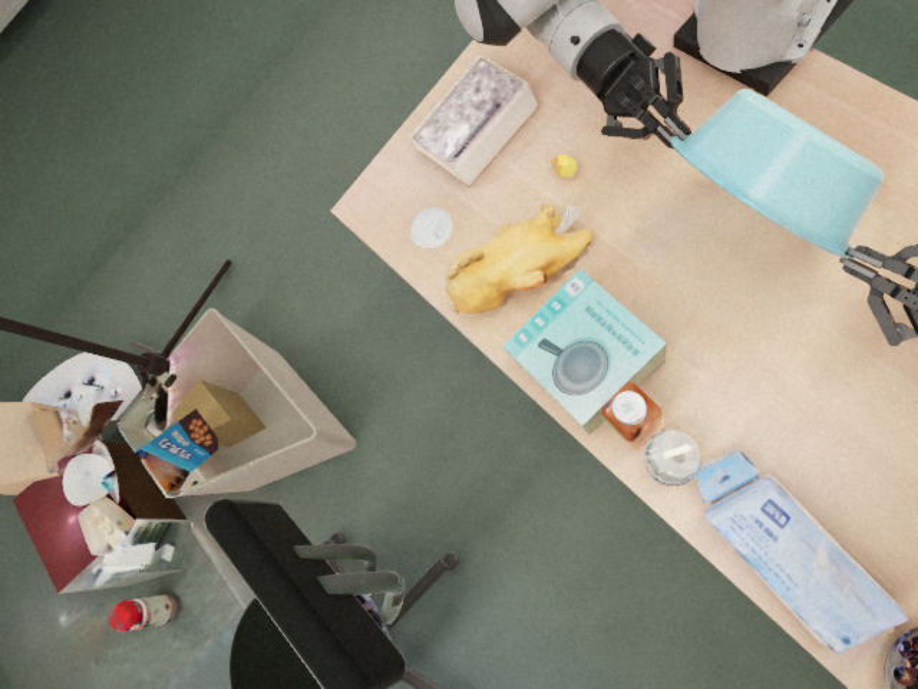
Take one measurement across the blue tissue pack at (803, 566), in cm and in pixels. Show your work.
Physical span ≈ 8.8 cm
Edges: (775, 594), (833, 538)
Span in the image = √((833 − 775)² + (594 − 538)²) = 81 px
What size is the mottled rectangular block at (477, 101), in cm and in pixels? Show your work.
Physical span ≈ 17.4 cm
Edges: (433, 153), (501, 73)
Span in the image = √((501 − 433)² + (153 − 73)²) = 105 px
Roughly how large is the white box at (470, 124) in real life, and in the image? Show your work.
Physical span ≈ 19.4 cm
Edges: (437, 163), (514, 74)
Span in the image = √((514 − 437)² + (163 − 74)²) = 118 px
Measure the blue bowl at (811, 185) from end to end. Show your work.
Physical span ≈ 19.3 cm
Edges: (705, 121), (863, 216)
Span in the image = √((863 − 705)² + (216 − 121)²) = 184 px
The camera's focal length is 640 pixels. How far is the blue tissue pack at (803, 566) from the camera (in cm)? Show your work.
Distance = focal length × physical span / span in the image = 640 × 8.8 / 81 = 69.5 cm
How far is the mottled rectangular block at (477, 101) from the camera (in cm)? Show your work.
Distance = focal length × physical span / span in the image = 640 × 17.4 / 105 = 106.1 cm
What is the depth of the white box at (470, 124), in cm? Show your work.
Distance = focal length × physical span / span in the image = 640 × 19.4 / 118 = 105.2 cm
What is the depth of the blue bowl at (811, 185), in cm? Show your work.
Distance = focal length × physical span / span in the image = 640 × 19.3 / 184 = 67.1 cm
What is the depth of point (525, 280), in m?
0.89
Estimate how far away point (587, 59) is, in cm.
81.8
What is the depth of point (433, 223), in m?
1.05
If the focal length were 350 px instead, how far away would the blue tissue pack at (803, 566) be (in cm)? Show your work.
Distance = focal length × physical span / span in the image = 350 × 8.8 / 81 = 38.0 cm
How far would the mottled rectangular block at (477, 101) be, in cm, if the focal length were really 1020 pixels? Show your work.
Distance = focal length × physical span / span in the image = 1020 × 17.4 / 105 = 169.0 cm
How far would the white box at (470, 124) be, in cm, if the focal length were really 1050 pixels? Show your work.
Distance = focal length × physical span / span in the image = 1050 × 19.4 / 118 = 172.6 cm
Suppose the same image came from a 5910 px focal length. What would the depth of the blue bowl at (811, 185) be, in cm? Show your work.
Distance = focal length × physical span / span in the image = 5910 × 19.3 / 184 = 619.9 cm
